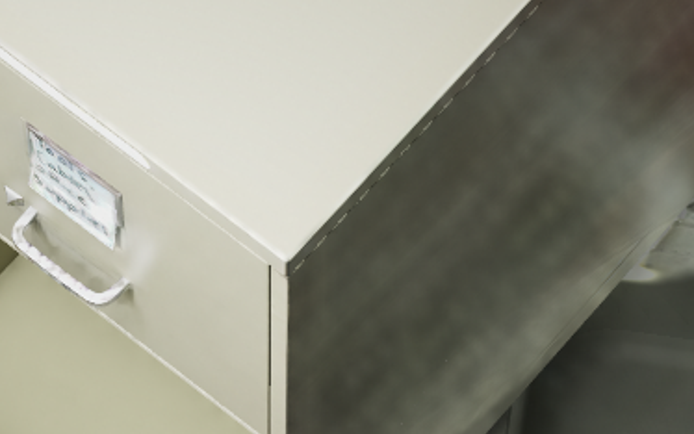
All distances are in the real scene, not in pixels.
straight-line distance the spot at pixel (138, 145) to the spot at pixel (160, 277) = 0.2 m.
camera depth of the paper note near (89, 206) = 3.2 m.
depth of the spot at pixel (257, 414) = 3.3 m.
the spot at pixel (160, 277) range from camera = 3.2 m.
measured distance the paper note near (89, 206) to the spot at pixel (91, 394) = 0.5 m.
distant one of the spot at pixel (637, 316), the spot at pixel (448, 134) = The spot at pixel (637, 316).
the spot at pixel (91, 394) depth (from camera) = 3.6 m.
